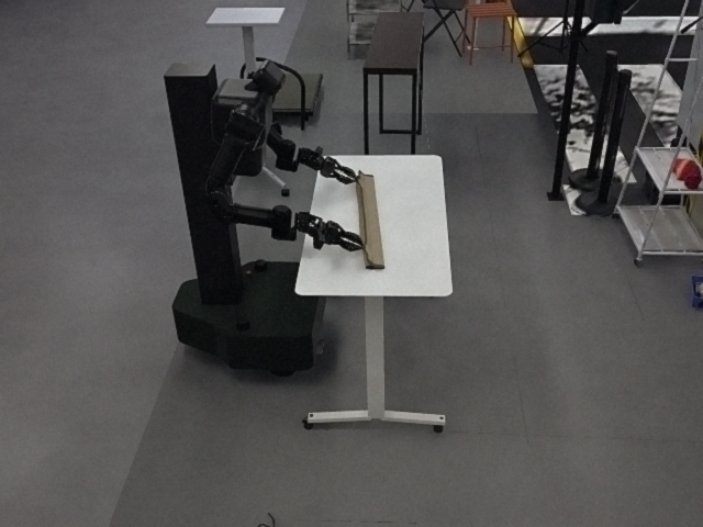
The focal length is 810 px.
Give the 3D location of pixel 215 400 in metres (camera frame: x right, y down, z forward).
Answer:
(-0.625, 0.631, 3.750)

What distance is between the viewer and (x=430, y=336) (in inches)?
161.68

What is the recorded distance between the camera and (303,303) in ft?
12.506

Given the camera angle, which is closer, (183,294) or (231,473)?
(231,473)

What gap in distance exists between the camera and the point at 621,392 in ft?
12.243

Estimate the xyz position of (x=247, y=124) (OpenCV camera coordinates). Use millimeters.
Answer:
(-396, -530, 3105)

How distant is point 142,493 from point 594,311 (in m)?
2.424

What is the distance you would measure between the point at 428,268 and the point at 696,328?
1.730 metres

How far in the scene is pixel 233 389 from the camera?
381.0 cm

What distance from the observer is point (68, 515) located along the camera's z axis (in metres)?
3.213

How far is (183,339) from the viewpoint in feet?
12.752

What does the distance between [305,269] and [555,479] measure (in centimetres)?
132.6

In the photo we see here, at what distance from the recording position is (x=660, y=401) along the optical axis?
144.78 inches

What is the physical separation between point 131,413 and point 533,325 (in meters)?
2.020

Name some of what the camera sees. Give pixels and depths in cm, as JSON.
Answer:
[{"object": "long brown strip", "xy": [366, 209], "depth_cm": 356.2}, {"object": "rack", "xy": [650, 225], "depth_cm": 444.6}]

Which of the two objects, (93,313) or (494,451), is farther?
(93,313)

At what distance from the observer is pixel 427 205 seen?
3616mm

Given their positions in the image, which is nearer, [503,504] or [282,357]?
[503,504]
